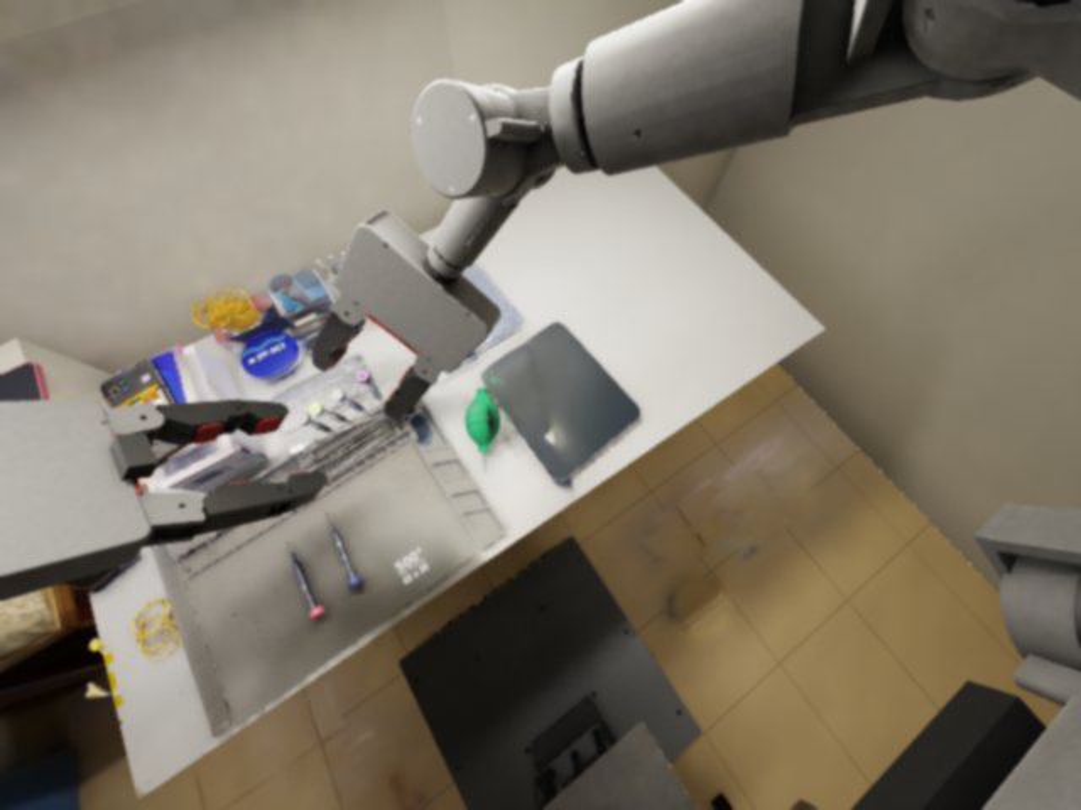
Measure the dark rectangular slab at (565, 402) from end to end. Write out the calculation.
True size ≈ 24.1 cm
Opposite edges: (521, 344), (601, 449)
Apparent size = √((601 − 521)² + (449 − 344)²) = 132 px
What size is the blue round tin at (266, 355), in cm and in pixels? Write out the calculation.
True size ≈ 9.9 cm
Opposite edges: (241, 355), (298, 355)
Apparent size = 298 − 241 = 57 px
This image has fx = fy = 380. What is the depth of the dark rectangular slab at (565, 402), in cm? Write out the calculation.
Distance from the camera = focal length × true size / apparent size = 380 × 24.1 / 132 = 69.4 cm
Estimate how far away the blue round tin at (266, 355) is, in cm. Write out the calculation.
Distance from the camera = focal length × true size / apparent size = 380 × 9.9 / 57 = 66.0 cm
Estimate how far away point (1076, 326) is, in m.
0.867
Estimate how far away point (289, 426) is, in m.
0.642
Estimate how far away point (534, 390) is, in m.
0.672
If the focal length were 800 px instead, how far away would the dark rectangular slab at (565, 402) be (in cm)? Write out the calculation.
Distance from the camera = focal length × true size / apparent size = 800 × 24.1 / 132 = 146.1 cm
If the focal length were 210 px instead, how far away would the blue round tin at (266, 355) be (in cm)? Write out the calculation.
Distance from the camera = focal length × true size / apparent size = 210 × 9.9 / 57 = 36.5 cm
